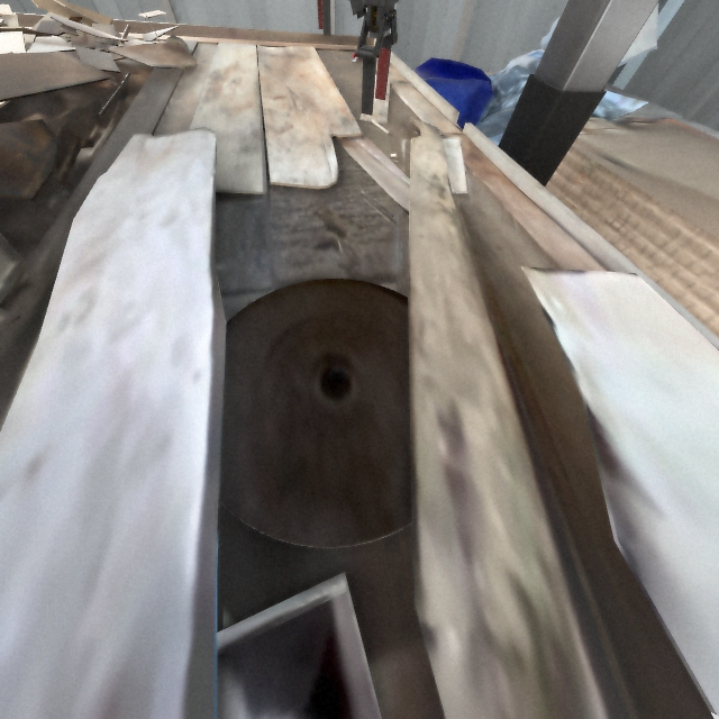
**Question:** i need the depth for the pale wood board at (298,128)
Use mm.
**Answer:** 521

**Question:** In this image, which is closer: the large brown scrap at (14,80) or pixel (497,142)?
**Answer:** large brown scrap at (14,80)

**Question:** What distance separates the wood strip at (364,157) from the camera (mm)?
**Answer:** 479

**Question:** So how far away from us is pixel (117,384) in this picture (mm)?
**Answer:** 168

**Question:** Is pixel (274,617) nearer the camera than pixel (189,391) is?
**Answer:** yes

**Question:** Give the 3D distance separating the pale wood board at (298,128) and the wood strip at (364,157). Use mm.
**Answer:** 176

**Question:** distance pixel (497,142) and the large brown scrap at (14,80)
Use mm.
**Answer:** 2115

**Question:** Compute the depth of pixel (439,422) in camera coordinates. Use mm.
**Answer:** 183

